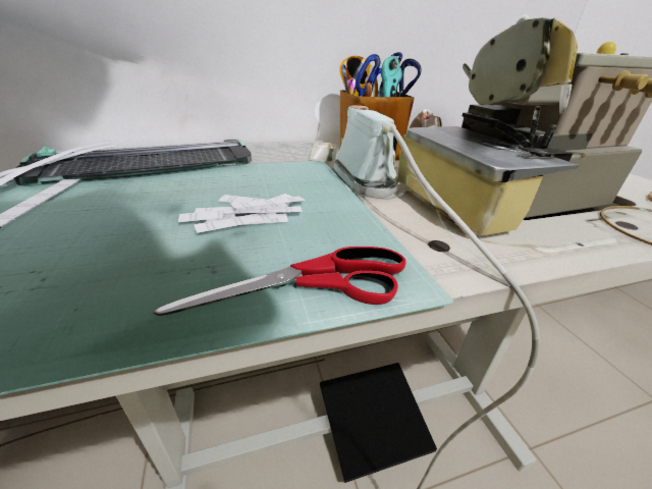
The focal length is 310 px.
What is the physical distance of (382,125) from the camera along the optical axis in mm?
457

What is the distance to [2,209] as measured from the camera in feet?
1.350

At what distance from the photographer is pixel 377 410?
0.925m

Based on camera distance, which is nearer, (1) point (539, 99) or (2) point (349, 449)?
(1) point (539, 99)

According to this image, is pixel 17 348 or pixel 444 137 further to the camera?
pixel 444 137

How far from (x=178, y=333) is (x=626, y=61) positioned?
601mm

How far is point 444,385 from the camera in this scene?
1021 mm

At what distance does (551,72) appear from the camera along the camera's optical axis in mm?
353

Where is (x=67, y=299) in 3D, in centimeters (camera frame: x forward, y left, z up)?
(27.4, 23.1, -4.9)

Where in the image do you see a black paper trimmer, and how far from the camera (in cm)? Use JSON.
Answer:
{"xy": [217, 150], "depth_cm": 64.2}

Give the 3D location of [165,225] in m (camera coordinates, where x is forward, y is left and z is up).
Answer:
(0.392, 0.205, 0.024)

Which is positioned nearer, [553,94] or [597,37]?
[553,94]

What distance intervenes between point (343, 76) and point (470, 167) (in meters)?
0.404

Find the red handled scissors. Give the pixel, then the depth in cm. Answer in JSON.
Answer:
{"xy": [341, 263], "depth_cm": 30.9}

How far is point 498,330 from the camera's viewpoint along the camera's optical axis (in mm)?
889

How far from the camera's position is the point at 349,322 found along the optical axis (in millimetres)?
264

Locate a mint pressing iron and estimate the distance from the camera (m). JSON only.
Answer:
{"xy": [357, 155], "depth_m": 0.519}

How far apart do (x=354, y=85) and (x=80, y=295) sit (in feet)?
1.981

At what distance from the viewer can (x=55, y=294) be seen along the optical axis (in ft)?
0.912

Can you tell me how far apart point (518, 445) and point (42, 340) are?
1.142 metres

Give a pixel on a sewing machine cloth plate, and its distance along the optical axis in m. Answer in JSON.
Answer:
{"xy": [479, 147], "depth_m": 0.418}

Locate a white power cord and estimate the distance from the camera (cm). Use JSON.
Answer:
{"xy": [527, 309], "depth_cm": 31.7}
